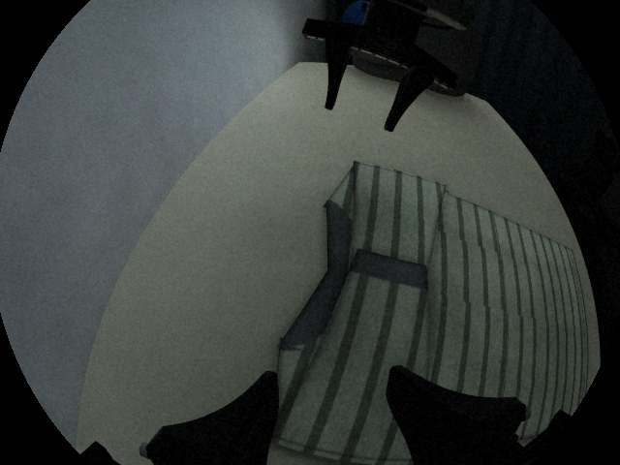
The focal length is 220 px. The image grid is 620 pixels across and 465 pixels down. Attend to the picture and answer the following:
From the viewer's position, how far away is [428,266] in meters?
0.176

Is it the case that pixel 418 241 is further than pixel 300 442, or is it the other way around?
pixel 418 241

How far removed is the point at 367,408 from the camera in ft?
0.381

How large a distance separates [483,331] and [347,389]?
0.133 metres

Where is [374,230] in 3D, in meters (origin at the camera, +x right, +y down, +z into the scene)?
(0.060, -0.002, 0.200)

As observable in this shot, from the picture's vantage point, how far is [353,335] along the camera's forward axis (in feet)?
0.481

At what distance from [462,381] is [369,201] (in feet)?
0.632

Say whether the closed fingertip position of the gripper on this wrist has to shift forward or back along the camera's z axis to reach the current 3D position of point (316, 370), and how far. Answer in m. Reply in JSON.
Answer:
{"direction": "forward", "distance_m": 0.041}

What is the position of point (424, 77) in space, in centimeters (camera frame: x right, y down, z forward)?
(10.5, -14.1, 14.7)

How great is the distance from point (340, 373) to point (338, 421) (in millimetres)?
38

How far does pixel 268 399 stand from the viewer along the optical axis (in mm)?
73

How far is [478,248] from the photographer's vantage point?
0.620 ft

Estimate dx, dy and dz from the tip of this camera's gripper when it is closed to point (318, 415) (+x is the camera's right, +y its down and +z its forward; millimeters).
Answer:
(-7, 47, 22)

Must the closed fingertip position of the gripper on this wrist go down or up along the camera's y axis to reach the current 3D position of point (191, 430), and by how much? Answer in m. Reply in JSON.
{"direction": "up", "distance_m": 0.025}

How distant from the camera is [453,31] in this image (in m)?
0.297

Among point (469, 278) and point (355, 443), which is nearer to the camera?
point (355, 443)

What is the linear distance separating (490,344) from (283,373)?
18.2 centimetres

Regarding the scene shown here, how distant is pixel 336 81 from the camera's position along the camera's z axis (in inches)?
6.81

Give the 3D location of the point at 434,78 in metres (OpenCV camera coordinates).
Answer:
(0.116, -0.143, 0.147)

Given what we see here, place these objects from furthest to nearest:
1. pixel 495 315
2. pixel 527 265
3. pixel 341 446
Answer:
pixel 527 265
pixel 495 315
pixel 341 446

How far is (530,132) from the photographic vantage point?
82.3 centimetres

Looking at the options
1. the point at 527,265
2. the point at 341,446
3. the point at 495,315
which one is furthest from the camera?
the point at 527,265

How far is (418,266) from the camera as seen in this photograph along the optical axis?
17.0 cm

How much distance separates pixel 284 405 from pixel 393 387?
0.085 meters

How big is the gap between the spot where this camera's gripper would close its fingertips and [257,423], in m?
0.052

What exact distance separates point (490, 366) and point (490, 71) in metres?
1.417

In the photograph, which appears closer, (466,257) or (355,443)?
(355,443)
